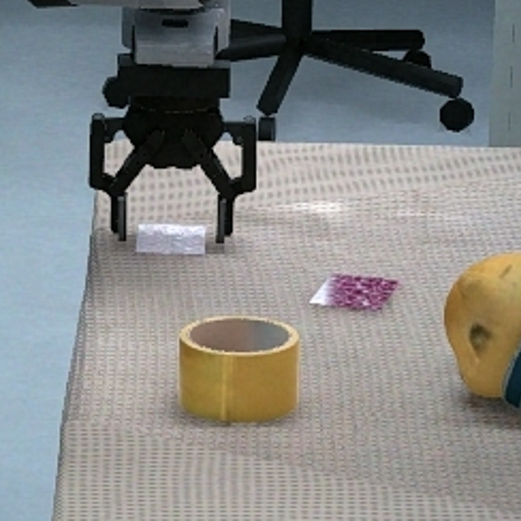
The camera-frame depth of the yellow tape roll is 2.74 metres.
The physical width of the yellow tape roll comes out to 0.09 metres.
